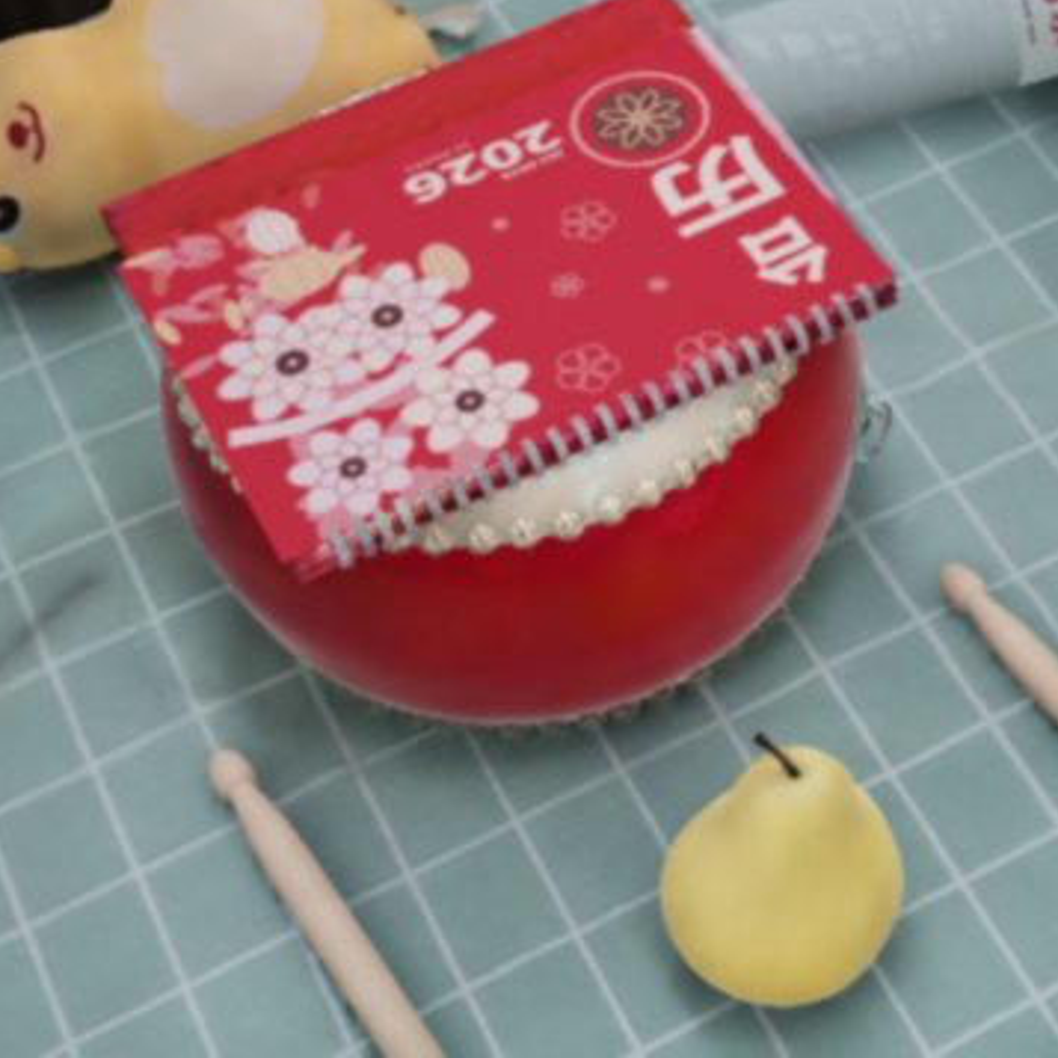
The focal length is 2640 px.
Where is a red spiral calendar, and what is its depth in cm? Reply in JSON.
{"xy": [686, 232], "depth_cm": 87.2}
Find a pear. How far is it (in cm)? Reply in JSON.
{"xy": [780, 911], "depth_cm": 80.7}
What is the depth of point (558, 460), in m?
0.83
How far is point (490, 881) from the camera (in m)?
0.88
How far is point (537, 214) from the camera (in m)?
0.88
